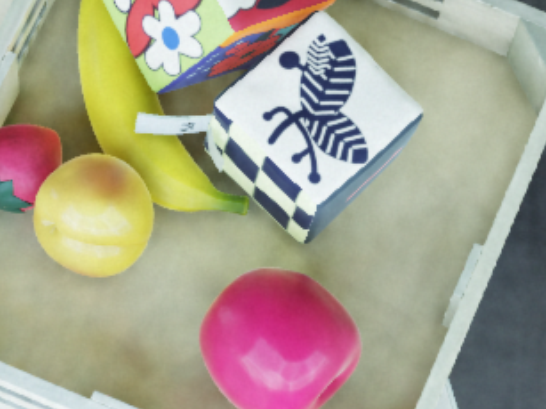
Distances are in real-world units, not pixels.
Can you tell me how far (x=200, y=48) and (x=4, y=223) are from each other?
0.467ft

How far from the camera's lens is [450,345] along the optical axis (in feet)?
4.243

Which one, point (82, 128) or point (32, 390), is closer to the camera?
point (32, 390)

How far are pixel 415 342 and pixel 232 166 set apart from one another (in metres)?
0.132

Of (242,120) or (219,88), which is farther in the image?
(219,88)

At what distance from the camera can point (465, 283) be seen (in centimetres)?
130.6

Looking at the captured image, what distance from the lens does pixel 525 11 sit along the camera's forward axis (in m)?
1.364

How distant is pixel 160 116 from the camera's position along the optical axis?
132.2cm

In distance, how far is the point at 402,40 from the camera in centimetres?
140.7

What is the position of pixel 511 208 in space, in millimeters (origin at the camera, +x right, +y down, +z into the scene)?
(122, 2, 1322)

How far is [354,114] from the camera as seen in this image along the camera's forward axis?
1302mm

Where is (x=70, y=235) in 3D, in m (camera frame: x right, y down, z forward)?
(-0.102, 0.016, 1.303)

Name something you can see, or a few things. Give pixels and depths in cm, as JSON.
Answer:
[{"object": "round fruit", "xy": [105, 224], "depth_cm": 129.8}, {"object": "strawberry", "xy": [24, 150], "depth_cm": 132.7}]

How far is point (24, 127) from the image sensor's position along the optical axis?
4.392 feet

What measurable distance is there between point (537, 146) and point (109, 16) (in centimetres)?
23.4

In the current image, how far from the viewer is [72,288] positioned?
4.407 ft

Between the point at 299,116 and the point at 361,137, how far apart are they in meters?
0.033

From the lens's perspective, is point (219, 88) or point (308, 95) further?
point (219, 88)
